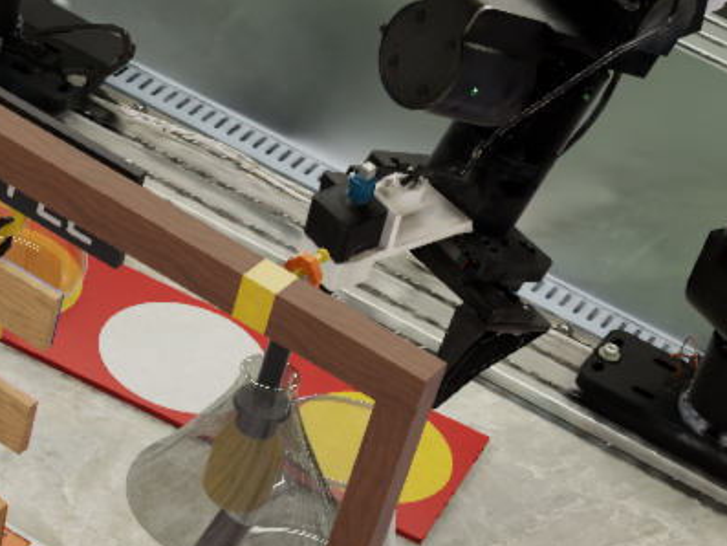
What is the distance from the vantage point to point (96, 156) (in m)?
1.256

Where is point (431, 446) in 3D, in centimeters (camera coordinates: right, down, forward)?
(4.3, 11.0, 168.6)

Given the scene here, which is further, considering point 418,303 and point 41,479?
point 418,303

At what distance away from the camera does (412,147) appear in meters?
1.973

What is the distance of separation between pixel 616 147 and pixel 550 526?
47.0cm

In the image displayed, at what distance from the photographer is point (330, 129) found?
6.444ft

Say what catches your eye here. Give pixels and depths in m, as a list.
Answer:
- clear dripper [253,491]: 1.270 m

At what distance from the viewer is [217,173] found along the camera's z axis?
1883mm

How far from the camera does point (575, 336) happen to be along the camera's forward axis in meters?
1.835

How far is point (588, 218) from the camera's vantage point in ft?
6.415

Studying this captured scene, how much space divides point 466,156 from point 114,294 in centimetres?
39.1

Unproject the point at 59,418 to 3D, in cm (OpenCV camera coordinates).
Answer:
(-18.8, 9.0, 162.1)

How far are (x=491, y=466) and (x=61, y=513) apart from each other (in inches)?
11.71

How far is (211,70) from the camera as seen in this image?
6.521 ft

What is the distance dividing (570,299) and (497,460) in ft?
0.671

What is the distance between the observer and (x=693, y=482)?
1745 mm
